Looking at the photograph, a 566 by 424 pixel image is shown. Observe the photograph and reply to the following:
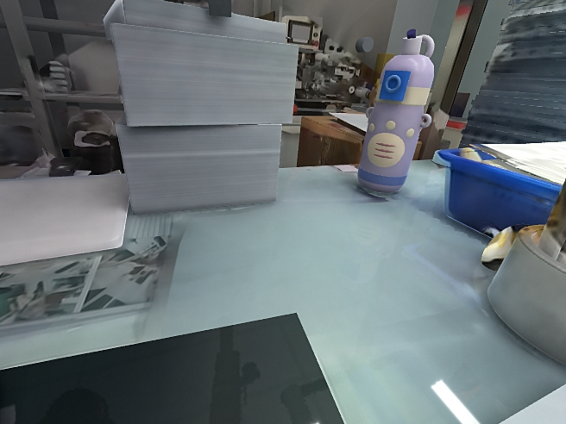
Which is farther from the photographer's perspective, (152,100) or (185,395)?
(152,100)

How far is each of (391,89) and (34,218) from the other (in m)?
0.44

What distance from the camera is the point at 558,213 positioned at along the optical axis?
0.18 meters

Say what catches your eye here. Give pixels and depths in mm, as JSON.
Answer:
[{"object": "purple water bottle", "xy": [385, 130], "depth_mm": 371}]

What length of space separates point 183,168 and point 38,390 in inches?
8.37

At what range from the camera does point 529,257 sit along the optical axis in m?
0.19

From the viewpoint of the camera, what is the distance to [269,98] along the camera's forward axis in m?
0.29

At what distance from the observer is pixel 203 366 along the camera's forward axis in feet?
0.50

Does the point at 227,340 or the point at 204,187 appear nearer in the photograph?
the point at 227,340

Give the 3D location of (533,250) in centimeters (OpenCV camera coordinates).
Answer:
(16.5, 2.5, 18.7)

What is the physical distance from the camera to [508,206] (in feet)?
0.95

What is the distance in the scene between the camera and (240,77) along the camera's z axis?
10.64 inches

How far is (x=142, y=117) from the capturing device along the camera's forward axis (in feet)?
0.80

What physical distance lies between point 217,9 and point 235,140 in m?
0.12

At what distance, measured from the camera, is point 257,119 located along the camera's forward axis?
0.980 feet

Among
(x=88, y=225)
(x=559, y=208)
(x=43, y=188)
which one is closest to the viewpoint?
(x=559, y=208)

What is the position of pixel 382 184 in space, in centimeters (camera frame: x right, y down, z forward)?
(14.3, -4.1, 40.1)

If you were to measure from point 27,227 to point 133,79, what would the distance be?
0.18 meters
